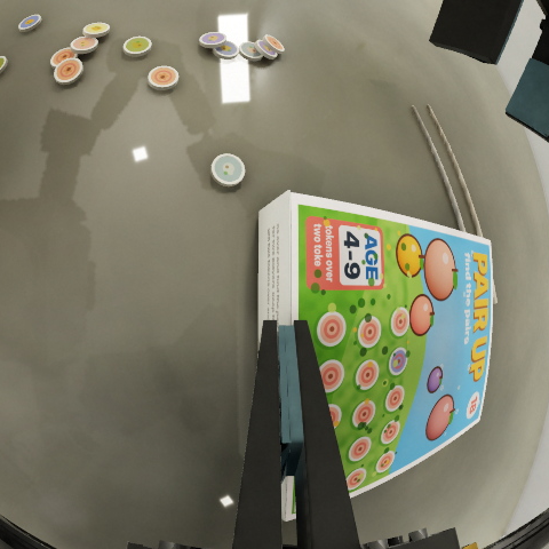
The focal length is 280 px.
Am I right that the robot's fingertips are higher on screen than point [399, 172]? No
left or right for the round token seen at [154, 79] left
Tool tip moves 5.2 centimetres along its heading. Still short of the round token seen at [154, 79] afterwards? Yes
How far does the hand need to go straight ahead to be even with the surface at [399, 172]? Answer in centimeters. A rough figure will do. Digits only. 13
